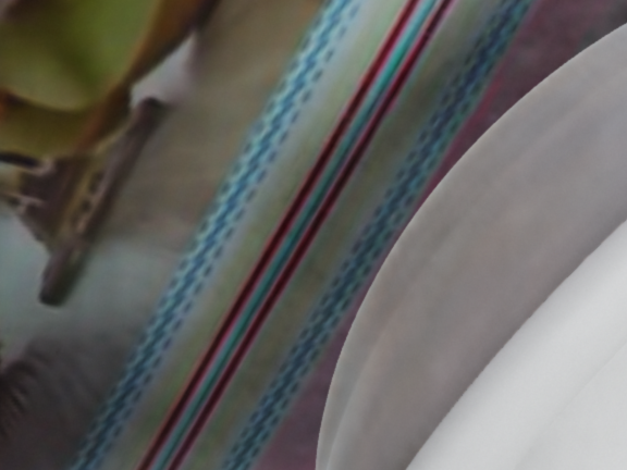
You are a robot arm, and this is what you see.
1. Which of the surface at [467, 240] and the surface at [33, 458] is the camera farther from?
surface at [33, 458]
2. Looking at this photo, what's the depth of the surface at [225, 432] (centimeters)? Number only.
16.5
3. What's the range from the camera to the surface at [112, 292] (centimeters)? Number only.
14.6
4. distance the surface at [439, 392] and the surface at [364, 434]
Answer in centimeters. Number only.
1.2
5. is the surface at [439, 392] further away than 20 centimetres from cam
No.
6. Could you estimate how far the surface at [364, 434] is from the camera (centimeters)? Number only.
10.7
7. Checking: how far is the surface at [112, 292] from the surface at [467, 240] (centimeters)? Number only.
5.3
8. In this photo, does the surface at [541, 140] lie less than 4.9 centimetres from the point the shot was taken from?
No.
